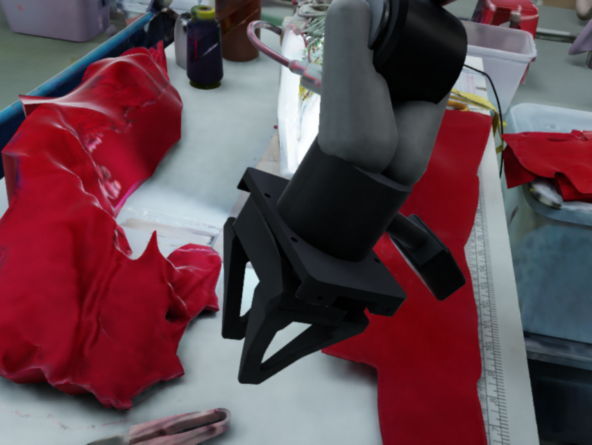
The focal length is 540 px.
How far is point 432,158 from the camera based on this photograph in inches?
26.15

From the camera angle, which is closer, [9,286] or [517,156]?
[9,286]

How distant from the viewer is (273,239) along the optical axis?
0.900 feet

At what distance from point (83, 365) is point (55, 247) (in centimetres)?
10.3

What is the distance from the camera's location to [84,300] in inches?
16.48

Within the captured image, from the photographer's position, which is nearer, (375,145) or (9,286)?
(375,145)

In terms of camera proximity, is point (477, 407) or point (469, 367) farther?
point (469, 367)

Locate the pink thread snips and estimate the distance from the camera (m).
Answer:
(147,431), 0.367 m

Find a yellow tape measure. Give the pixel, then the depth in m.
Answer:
(494, 121), 0.858 m

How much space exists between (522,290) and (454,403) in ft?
2.230

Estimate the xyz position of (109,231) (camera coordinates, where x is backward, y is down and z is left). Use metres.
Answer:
(-0.452, 0.007, 0.153)

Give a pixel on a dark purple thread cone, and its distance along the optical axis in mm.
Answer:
(207,48), 786 mm

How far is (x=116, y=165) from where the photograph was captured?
571 millimetres

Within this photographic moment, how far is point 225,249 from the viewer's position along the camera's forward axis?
319 millimetres

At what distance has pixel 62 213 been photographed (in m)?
0.456

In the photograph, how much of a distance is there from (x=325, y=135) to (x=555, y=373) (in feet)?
3.415

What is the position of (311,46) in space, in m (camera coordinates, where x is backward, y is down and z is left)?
(-0.423, -0.137, -0.012)

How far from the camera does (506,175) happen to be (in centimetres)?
93.6

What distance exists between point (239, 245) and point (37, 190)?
242 millimetres

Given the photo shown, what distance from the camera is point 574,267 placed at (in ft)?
3.082
